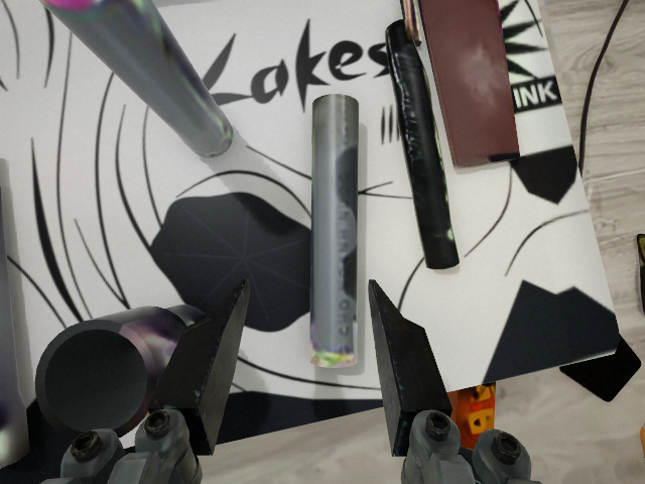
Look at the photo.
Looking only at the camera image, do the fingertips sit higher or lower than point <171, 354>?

higher

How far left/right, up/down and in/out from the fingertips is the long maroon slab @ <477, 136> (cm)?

right by 9.5 cm, then up by 3.3 cm, then forward by 9.5 cm

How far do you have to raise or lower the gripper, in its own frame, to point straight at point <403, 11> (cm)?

up by 9.6 cm

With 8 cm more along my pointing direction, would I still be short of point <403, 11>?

yep

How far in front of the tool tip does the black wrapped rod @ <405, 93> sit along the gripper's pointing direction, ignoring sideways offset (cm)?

about 10.8 cm

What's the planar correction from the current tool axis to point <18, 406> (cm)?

left by 16.0 cm, then down by 8.9 cm

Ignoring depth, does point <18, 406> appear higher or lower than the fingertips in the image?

lower

